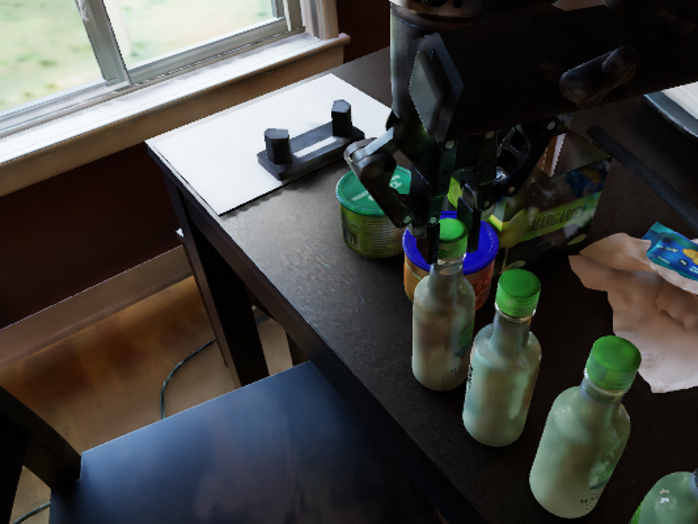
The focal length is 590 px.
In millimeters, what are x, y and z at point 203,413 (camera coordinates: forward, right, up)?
(841, -206, -214)

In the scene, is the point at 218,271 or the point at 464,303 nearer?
the point at 464,303

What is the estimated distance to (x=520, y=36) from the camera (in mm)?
239

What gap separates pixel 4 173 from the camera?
1.265 metres

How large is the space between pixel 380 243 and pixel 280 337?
95.9cm

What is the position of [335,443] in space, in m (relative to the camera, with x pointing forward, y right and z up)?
(0.788, -0.017, -0.240)

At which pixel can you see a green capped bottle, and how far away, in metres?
(496,354), 0.403 metres

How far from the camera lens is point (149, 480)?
775 mm

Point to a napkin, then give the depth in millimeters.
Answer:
(672,313), 545 millimeters

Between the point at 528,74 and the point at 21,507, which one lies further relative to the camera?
the point at 21,507

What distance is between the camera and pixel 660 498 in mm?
331

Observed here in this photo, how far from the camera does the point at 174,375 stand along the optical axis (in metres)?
1.460

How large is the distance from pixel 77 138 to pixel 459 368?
1125 mm

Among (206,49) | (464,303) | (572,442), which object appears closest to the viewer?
(572,442)

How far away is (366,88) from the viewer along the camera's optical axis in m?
0.901

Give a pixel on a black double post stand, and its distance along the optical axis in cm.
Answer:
[288, 153], 72.8 cm

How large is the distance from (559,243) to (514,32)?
403mm

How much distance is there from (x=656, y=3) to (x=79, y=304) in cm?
157.1

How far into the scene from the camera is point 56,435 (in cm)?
76.4

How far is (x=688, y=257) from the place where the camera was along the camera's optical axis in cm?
57.9
